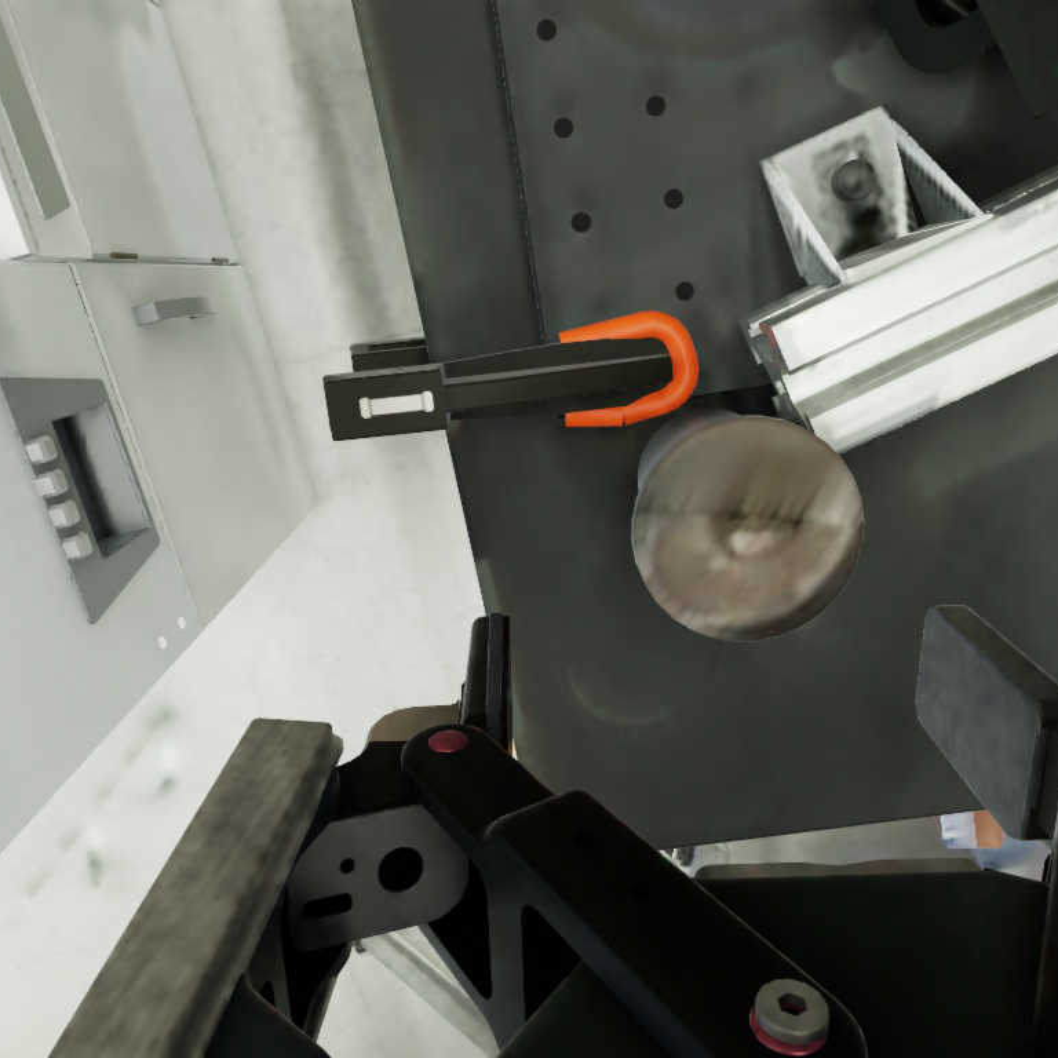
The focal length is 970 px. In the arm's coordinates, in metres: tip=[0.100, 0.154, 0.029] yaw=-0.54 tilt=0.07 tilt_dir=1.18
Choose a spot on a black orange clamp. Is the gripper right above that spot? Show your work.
Black orange clamp: pixel (644, 346)
Going straight down, the gripper lands at: (657, 538)
Gap right in the image: about 0.003 m
Gap up in the image: about 0.044 m
Image right, in the arm's axes = (cos(yaw), sin(yaw)) = (cos(-0.54), sin(-0.54)) = (0.858, -0.514)
Image up, in the arm's axes = (-sin(yaw), cos(yaw)) = (0.514, 0.858)
Move = gap right * image right + gap up * image up = 0.003 * (0.858, -0.514) + 0.044 * (0.514, 0.858) = (0.025, 0.036) m
Target = tip + move = (0.100, 0.154) + (0.025, 0.036) = (0.125, 0.190) m
Distance to move = sqrt(0.025^2 + 0.036^2) = 0.044 m
Lined up (within 0.02 m)? 0.044 >= 0.02, so no
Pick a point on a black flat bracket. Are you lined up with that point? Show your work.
Black flat bracket: pixel (1040, 46)
Going straight down, the gripper lands at: (657, 538)
Gap right in the image: about 0.090 m
Gap up in the image: about 0.114 m
Image right, in the arm's axes = (cos(yaw), sin(yaw)) = (cos(-0.54), sin(-0.54)) = (0.858, -0.514)
Image up, in the arm's axes = (-sin(yaw), cos(yaw)) = (0.514, 0.858)
Move = gap right * image right + gap up * image up = 0.090 * (0.858, -0.514) + 0.114 * (0.514, 0.858) = (0.136, 0.052) m
Target = tip + move = (0.100, 0.154) + (0.136, 0.052) = (0.236, 0.206) m
Distance to move = sqrt(0.136^2 + 0.052^2) = 0.146 m
Lined up (within 0.02 m)? 0.146 >= 0.02, so no
